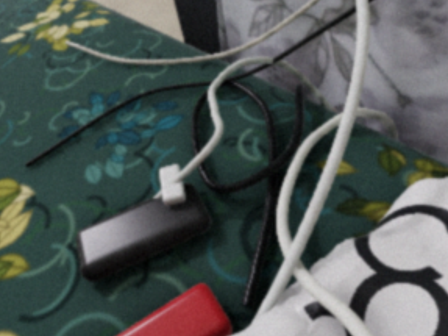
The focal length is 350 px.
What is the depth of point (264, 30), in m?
0.297
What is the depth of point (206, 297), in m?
0.137
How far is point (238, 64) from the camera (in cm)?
19.8
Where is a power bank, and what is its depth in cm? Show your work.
Position in the image: (180, 224)
Opposite edges: (79, 259), (204, 203)
Size in pixels = √((204 - 79)² + (259 - 203)²) = 137 px
True size ≈ 6.4 cm
Distance = focal length · true size / size in pixels = 350 · 6.4 / 137 = 16.4 cm
